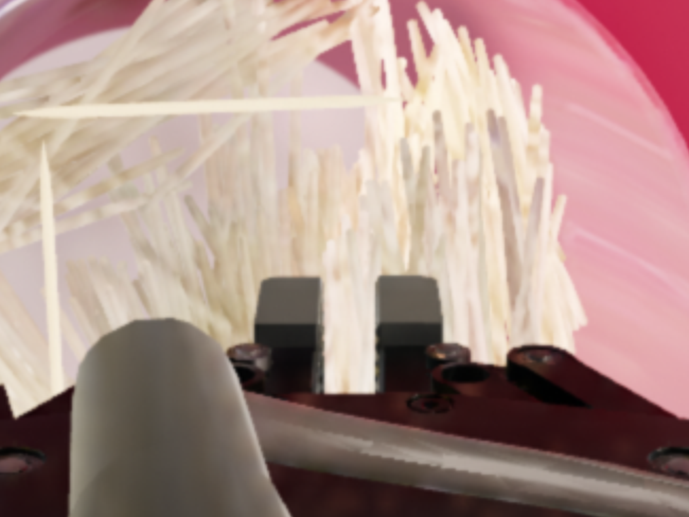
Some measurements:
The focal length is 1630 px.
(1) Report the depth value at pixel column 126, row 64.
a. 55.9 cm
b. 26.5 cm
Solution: b.
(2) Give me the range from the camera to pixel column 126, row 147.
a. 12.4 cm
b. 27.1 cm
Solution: b.
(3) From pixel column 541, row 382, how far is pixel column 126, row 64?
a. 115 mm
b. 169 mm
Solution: a.
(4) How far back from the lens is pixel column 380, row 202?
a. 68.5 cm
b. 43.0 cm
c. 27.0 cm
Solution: c.
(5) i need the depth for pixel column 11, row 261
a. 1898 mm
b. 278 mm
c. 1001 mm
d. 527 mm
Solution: b.
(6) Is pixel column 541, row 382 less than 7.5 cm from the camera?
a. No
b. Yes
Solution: a.
